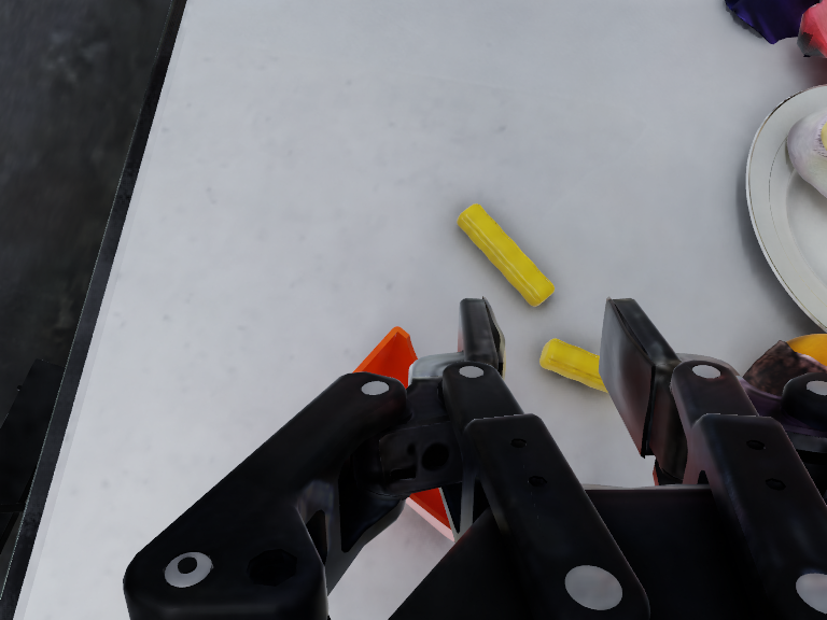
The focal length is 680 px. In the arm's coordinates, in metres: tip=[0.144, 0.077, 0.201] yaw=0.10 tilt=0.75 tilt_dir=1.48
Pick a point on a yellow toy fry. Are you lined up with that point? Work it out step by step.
Yellow toy fry: pixel (510, 263)
Going straight down, the gripper lands at: (446, 409)
Error right in the picture: about 0.026 m
Error up in the picture: about 0.064 m
Picture right, in the arm's axes = (cos(yaw), sin(yaw)) = (cos(0.10), sin(0.10)) = (0.995, 0.100)
Picture up, in the arm's axes = (-sin(yaw), cos(yaw)) = (-0.100, 0.995)
Move = error right * picture right + error up * picture up = 0.026 * (0.995, 0.100) + 0.064 * (-0.100, 0.995) = (0.019, 0.066) m
Goal = tip + move = (0.144, 0.077) + (0.019, 0.066) = (0.163, 0.143) m
Length of the move = sqrt(0.019^2 + 0.066^2) = 0.069 m
Lined up (within 0.02 m)? 0.069 >= 0.02, so no
